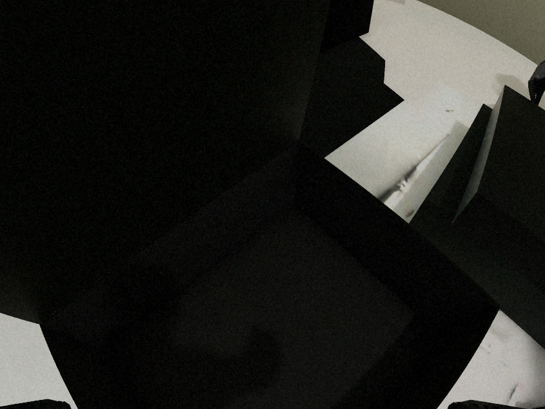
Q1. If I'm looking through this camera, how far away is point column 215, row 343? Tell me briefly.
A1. About 28.9 cm.

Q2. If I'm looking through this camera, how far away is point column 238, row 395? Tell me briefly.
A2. About 25.9 cm.

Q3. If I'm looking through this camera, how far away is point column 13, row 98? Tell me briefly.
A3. About 8.0 cm.

